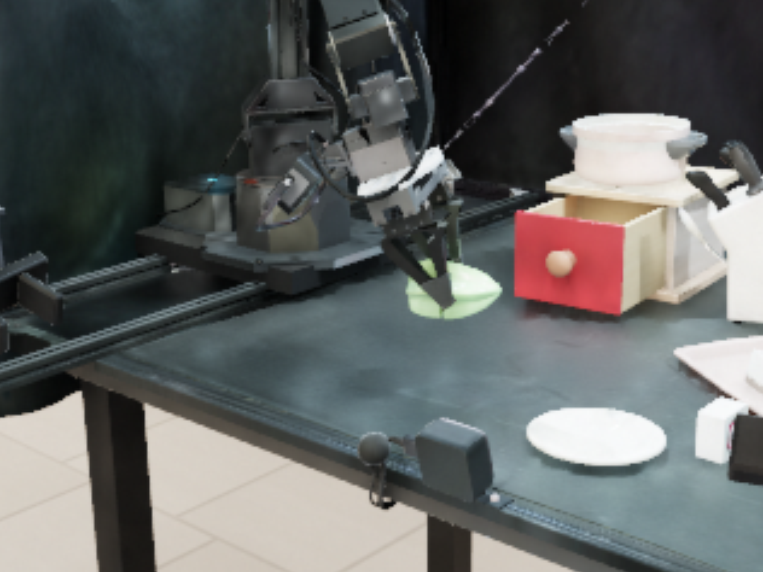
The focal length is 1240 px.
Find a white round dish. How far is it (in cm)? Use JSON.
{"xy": [590, 435], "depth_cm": 94.6}
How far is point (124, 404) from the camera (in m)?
1.36
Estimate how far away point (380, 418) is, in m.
1.00
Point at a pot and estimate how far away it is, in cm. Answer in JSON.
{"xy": [638, 146], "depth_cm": 124.3}
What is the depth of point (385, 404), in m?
1.03
